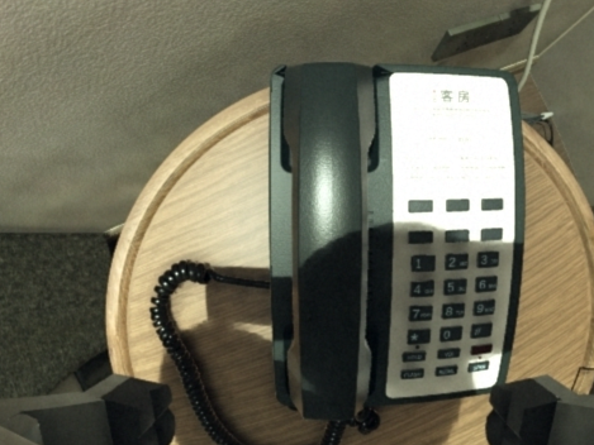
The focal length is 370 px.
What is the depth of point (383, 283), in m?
0.20
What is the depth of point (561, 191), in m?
0.23
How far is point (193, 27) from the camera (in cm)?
23.6
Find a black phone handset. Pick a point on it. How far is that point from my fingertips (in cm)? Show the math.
Where the fingertips would meet: pixel (330, 420), depth ≈ 7.5 cm
Black phone handset: pixel (331, 388), depth ≈ 16.5 cm
Ahead = object depth − fingertip depth = 16.5 − 7.5 = 9.0 cm
Right of the fingertips ≈ 0.4 cm
Down from the fingertips ≈ 4.9 cm
Straight-line distance = √(ahead² + right² + down²) = √(9.0² + 0.4² + 4.9²) = 10.3 cm
